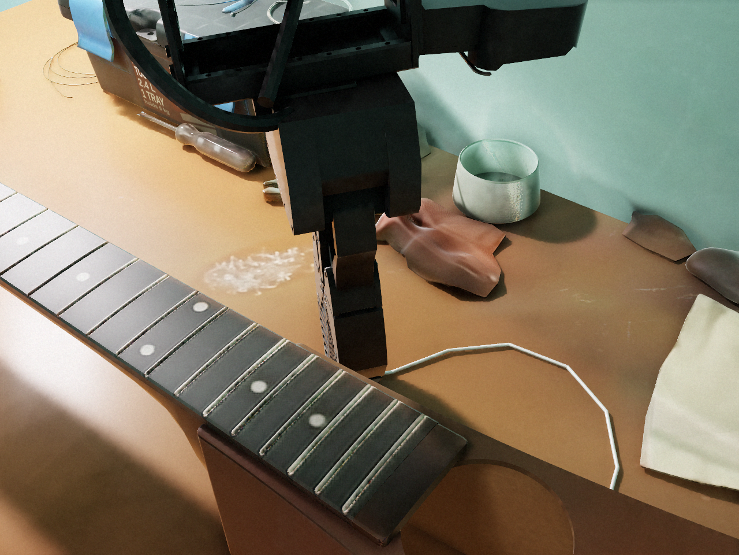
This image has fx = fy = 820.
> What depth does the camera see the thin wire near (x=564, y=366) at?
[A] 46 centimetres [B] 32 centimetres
A
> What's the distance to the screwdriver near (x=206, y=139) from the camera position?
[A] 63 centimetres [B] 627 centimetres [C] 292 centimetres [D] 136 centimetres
A
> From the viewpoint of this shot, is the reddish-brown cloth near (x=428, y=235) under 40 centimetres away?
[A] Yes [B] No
B
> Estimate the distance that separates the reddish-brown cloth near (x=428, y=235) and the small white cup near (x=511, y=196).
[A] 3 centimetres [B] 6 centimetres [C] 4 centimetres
B
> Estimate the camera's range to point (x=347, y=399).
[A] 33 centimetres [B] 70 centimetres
A
